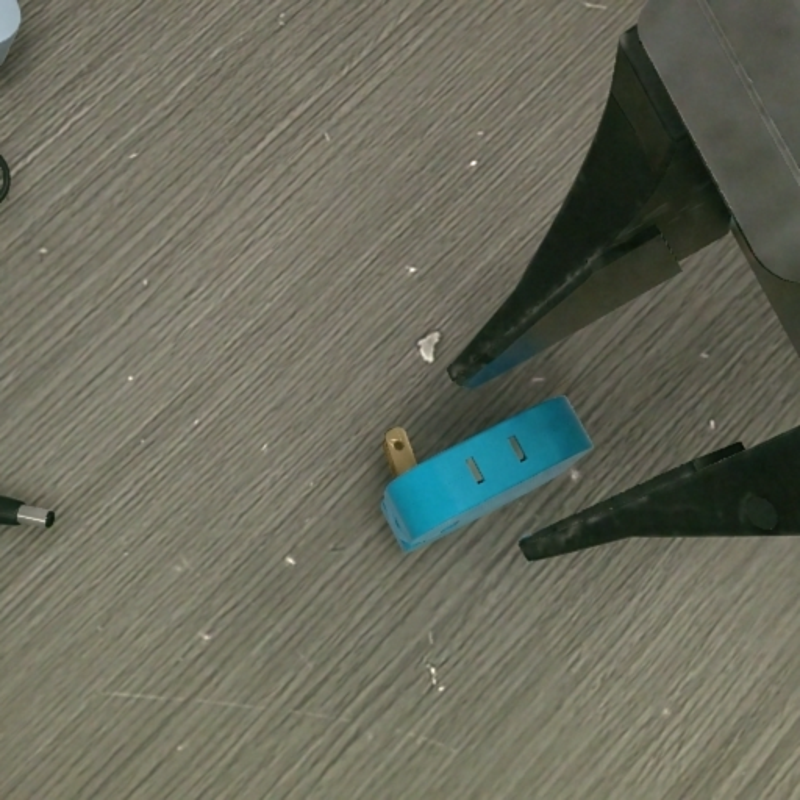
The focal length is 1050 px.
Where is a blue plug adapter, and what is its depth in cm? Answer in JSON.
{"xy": [510, 452], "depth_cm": 27.5}
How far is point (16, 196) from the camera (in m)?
0.352
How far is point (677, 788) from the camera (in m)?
0.320
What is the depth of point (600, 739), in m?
0.322
